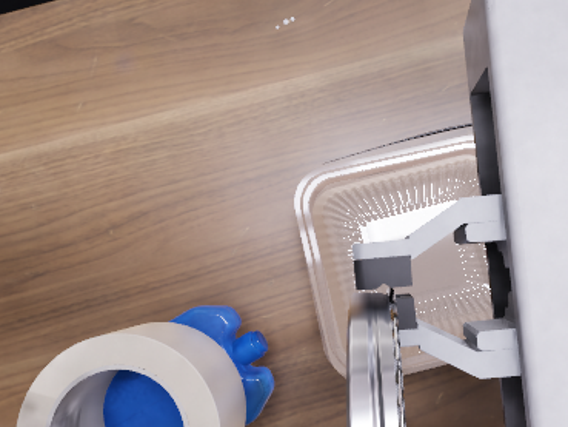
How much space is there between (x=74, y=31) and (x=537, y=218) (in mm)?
376

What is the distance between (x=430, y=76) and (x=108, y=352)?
11.00 inches

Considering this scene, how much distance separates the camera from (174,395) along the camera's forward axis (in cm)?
25.2

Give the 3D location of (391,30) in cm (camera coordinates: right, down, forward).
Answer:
(8.3, -13.8, 32.7)

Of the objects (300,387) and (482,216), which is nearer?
(482,216)

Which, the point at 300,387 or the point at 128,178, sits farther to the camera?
the point at 128,178

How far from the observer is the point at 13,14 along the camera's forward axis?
390mm

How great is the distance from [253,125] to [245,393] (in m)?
0.191

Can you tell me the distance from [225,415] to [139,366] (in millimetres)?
56

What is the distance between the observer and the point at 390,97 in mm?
321

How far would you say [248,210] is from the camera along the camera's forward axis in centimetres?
33.4

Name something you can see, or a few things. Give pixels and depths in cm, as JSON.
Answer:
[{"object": "jar lid", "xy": [368, 395], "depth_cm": 10.0}]

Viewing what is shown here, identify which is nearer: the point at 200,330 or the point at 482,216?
the point at 482,216

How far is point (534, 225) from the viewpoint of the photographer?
11.3 cm

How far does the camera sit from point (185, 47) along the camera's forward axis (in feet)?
1.176

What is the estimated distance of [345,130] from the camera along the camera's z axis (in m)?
0.326

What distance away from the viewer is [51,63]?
378mm

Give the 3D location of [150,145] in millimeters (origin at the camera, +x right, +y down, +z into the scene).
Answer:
(-97, -50, 355)
